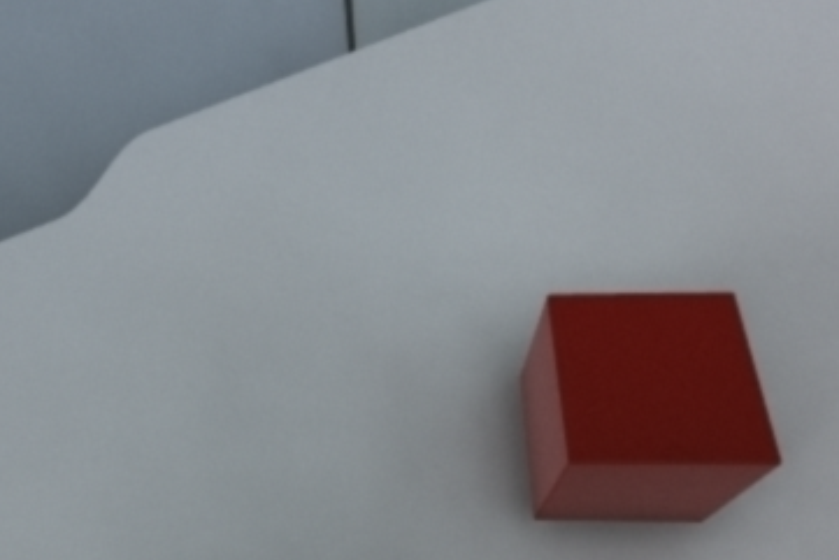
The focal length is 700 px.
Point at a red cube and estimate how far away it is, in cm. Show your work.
Location: (658, 393)
Edges: (523, 407), (766, 407)
Apparent size = 766 - 523 = 243 px
Actual size ≈ 6.1 cm
Distance = focal length * actual size / apparent size = 700 * 6.1 / 243 = 17.6 cm
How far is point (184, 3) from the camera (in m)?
0.26
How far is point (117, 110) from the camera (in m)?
0.28
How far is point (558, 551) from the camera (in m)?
0.20
